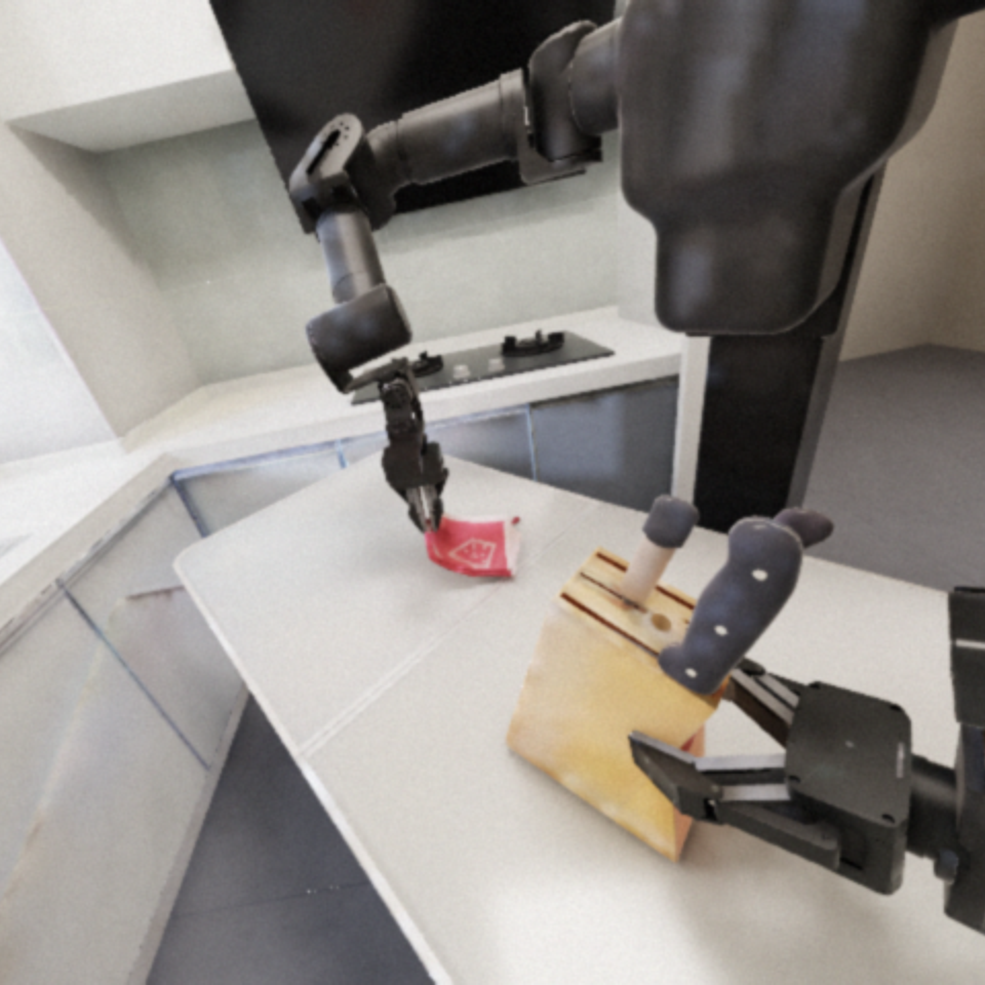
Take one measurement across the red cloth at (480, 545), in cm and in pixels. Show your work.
Real size ≈ 14.8 cm
Edge pixels: (425, 541), (518, 548)
Size in pixels = √((518 − 425)² + (548 − 541)²) = 93 px
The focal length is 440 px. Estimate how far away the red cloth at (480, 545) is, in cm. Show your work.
Depth = focal length × real size / size in pixels = 440 × 14.8 / 93 = 70.0 cm
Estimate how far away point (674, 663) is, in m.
0.246
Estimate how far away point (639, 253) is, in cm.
140.2
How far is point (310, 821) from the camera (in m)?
1.067
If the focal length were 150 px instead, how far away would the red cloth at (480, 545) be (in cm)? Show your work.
Depth = focal length × real size / size in pixels = 150 × 14.8 / 93 = 23.9 cm
